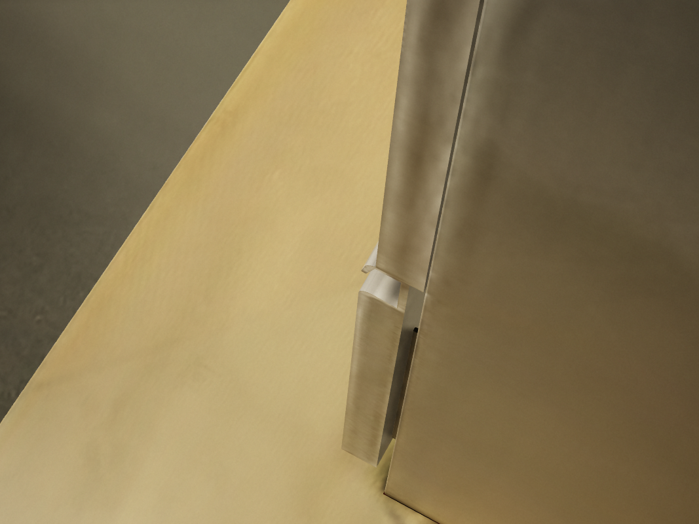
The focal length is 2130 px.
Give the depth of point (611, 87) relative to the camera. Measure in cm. 56.1 centimeters.
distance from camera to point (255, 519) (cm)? 111.5 centimeters.
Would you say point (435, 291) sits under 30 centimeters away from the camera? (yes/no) No.
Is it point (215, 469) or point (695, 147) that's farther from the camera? Point (215, 469).
